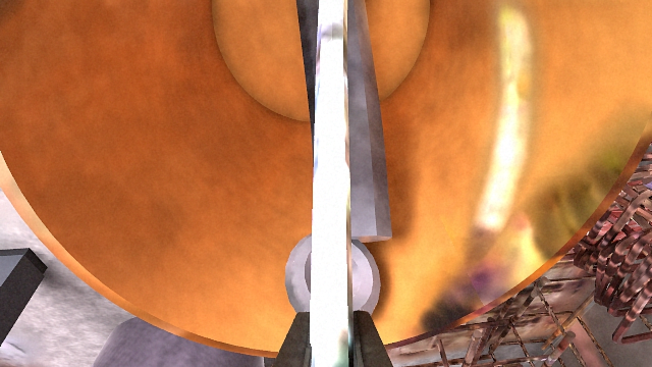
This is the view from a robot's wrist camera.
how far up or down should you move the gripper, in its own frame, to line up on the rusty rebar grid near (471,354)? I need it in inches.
10.7 in down

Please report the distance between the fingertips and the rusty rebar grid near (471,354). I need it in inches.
about 14.0 in

